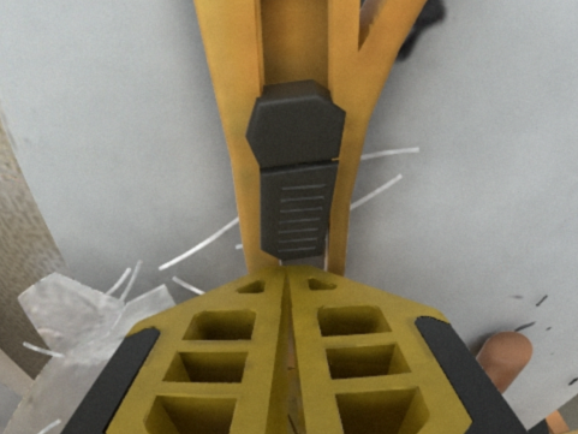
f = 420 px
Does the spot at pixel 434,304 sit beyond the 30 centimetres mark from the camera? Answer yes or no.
No
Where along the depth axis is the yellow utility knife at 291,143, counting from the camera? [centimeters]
Around 6.9 centimetres
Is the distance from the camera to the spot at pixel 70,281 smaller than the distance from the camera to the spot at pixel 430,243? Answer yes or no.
Yes
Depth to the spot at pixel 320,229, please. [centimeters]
Around 8.3 centimetres
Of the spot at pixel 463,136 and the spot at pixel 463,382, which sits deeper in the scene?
The spot at pixel 463,136
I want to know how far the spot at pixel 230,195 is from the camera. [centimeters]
Around 9.5 centimetres
